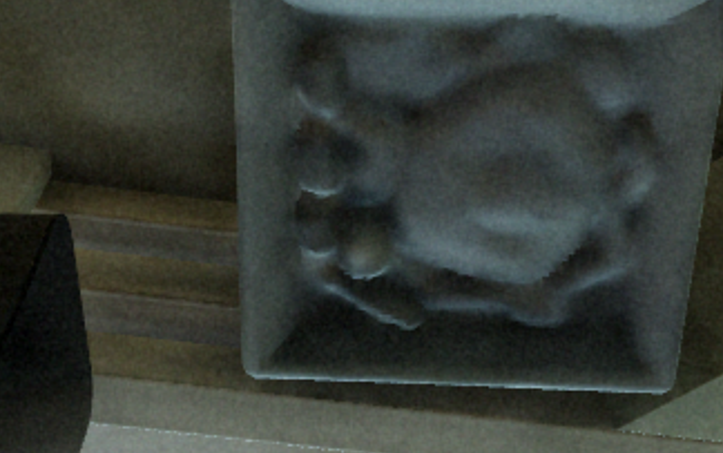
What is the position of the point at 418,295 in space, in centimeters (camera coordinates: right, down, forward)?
(0.7, 0.8, 15.8)

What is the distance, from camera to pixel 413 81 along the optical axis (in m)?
0.146

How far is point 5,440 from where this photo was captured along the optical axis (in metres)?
0.096

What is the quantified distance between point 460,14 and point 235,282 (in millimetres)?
64

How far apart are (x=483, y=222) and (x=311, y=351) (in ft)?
0.090

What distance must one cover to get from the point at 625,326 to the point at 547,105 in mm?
33

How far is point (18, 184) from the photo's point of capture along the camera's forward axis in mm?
195

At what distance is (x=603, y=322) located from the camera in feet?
0.524

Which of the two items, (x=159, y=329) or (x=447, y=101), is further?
(x=159, y=329)

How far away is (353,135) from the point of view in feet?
0.482

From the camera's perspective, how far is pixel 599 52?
5.62 inches

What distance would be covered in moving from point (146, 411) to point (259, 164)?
1.66 inches

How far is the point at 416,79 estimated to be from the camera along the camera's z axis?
0.146m

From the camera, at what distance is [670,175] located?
0.147 meters

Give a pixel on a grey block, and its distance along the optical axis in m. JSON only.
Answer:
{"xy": [425, 23], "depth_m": 0.142}

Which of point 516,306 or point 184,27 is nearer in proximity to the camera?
point 516,306

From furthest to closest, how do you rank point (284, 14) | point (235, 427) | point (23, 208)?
point (23, 208), point (235, 427), point (284, 14)

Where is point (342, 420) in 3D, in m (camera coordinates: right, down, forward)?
(-0.002, 0.025, 0.169)
